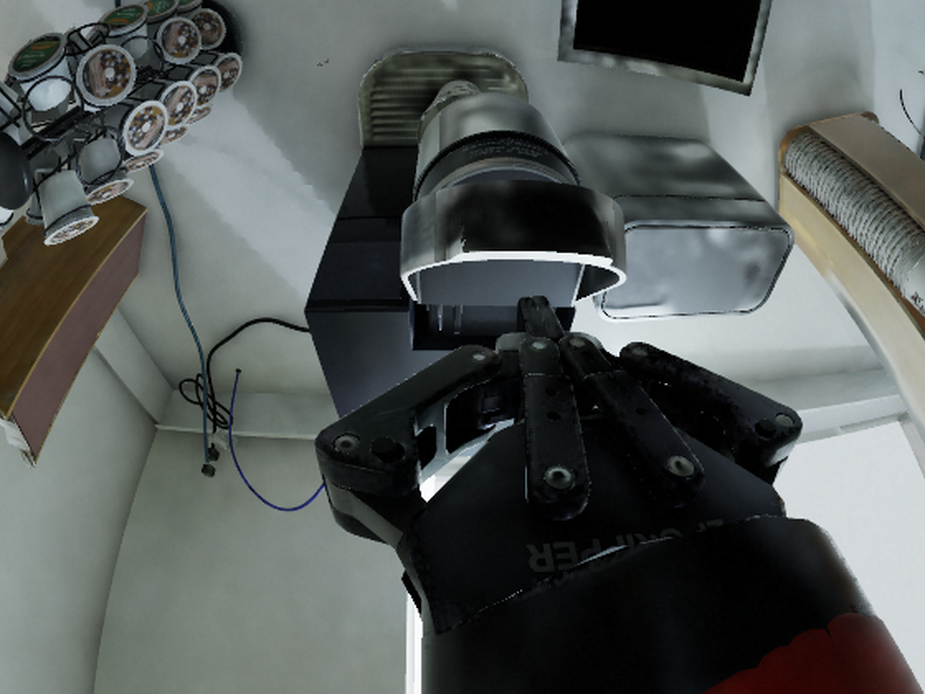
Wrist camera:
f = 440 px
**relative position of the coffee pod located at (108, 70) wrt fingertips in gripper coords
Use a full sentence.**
Reaching the coffee pod located at (108, 70) means the fingers travel 11.2 in to the left, 5.9 in up and 5.0 in forward.

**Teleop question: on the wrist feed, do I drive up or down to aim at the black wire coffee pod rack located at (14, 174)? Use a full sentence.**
To point straight at the black wire coffee pod rack located at (14, 174), the robot's hand shifts in its camera picture up.

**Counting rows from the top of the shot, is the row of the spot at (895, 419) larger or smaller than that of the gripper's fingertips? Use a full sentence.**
The row number is larger for the spot at (895, 419).

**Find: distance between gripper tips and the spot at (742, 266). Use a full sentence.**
The separation between the fingertips and the spot at (742, 266) measures 15.1 in.

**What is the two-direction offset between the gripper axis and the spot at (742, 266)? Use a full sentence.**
To line the gripper up with the spot at (742, 266) in its own frame, it should move 11.6 in to the right and 2.0 in down.

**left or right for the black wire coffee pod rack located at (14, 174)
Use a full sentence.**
To center on the black wire coffee pod rack located at (14, 174), the arm must translate left.

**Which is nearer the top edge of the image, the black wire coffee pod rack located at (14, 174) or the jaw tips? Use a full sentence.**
The black wire coffee pod rack located at (14, 174) is nearer the top of the image than the jaw tips.

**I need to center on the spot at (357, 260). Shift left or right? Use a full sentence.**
With respect to the fingers, the spot at (357, 260) is located on the left.

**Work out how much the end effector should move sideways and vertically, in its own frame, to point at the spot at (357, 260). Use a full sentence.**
Aligning the claw with the spot at (357, 260) in the tool frame takes 4.1 in to the left and 1.4 in down.

